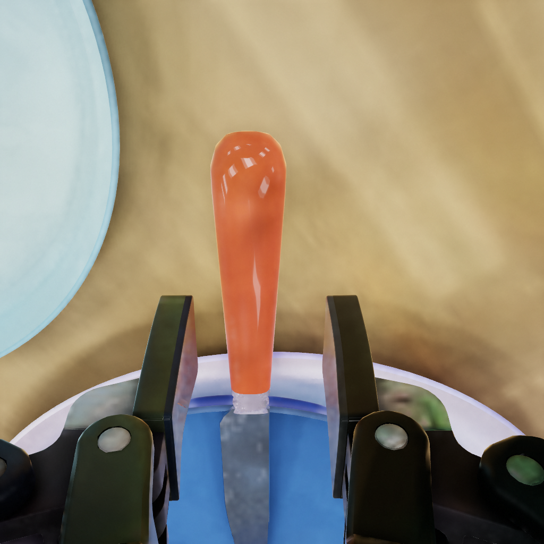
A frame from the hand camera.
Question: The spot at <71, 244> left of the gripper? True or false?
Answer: true

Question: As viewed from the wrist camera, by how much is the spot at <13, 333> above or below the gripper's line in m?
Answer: 0.032 meters down

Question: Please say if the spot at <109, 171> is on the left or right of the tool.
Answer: left

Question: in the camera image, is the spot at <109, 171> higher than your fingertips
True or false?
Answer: true

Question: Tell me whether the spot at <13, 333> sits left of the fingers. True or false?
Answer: true

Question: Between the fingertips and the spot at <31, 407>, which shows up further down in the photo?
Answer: the spot at <31, 407>

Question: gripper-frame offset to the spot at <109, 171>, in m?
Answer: 0.039 meters left, 0.022 meters up, 0.039 meters forward

